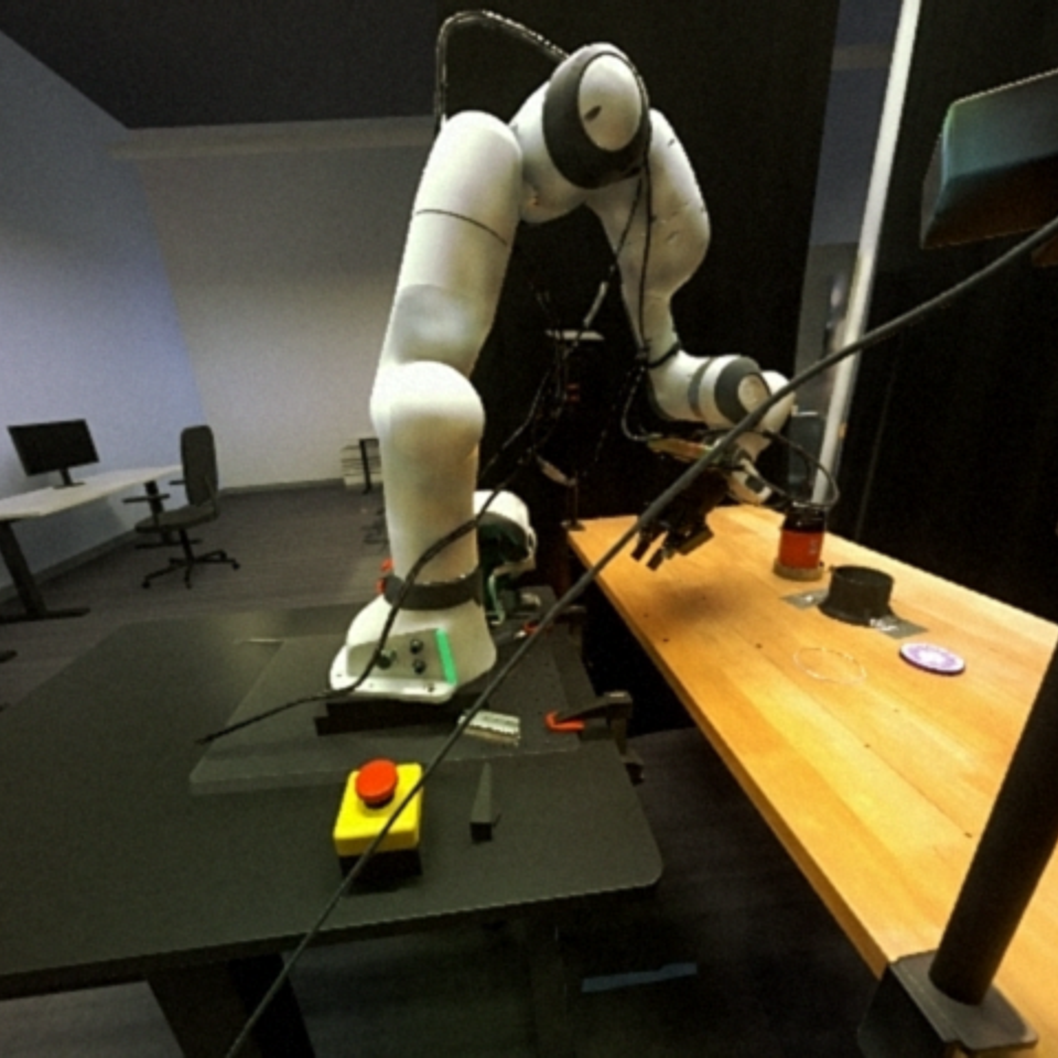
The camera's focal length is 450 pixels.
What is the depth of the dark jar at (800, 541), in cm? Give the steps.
Actual size ≈ 12.1 cm
Opposite edges: (798, 568), (803, 507)
Apparent size = √((803 − 798)² + (568 − 507)²) = 61 px
Depth = focal length × actual size / apparent size = 450 × 12.1 / 61 = 89.3 cm
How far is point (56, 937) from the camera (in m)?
0.387
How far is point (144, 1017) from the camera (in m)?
0.988
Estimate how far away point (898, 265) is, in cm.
103.2
